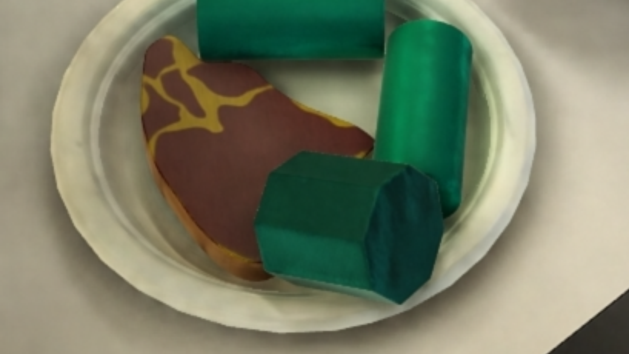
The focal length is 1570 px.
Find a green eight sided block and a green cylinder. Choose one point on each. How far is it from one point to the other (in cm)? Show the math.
Green eight sided block: at (376, 213), depth ≈ 43.6 cm
Green cylinder: at (286, 17), depth ≈ 50.3 cm
Difference across the image ≈ 6.9 cm
Depth difference = 50.3 - 43.6 = 6.7 cm
Straight-line distance = sqrt(difference across the image^2 + depth difference^2) = sqrt(6.9^2 + 6.7^2) = 9.6 cm
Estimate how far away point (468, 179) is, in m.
0.499
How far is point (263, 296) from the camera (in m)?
0.459
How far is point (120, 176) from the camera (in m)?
0.491
